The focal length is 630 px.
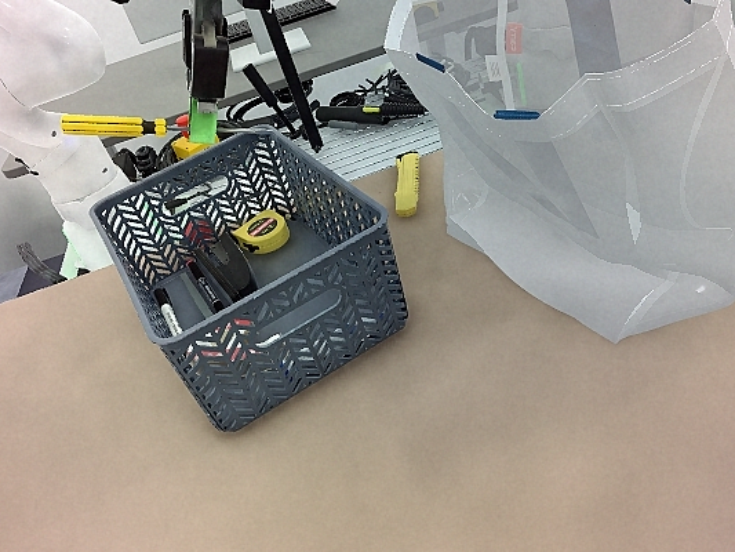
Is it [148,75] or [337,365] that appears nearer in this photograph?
[337,365]

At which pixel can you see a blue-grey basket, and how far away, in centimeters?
[323,272], 50.6 centimeters

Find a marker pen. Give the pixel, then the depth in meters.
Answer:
[171,322], 0.665 meters

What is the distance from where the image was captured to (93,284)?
2.607 ft

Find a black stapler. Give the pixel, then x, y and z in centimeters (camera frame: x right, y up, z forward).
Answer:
(240,284), at (-13.4, -0.9, 66.1)

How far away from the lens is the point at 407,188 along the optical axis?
2.487 feet

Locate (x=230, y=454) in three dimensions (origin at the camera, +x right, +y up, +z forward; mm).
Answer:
(-116, -151, 530)

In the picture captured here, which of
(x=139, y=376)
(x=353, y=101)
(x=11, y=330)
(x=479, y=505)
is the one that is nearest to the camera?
(x=479, y=505)

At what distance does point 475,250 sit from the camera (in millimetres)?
659

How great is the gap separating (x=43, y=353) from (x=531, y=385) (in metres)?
0.539

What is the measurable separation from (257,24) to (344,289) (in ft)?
3.638

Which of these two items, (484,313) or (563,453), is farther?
(484,313)

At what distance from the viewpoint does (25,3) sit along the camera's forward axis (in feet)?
2.682

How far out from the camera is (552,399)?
49.4 cm

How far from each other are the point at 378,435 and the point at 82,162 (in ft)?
2.259

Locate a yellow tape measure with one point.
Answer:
[276,233]

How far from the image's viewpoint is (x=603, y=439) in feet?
1.498

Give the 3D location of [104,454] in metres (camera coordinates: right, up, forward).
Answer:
(-0.239, -0.162, 0.565)

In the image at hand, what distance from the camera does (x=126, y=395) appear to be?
61.9 cm

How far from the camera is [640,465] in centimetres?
43.5

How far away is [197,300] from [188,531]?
0.920ft
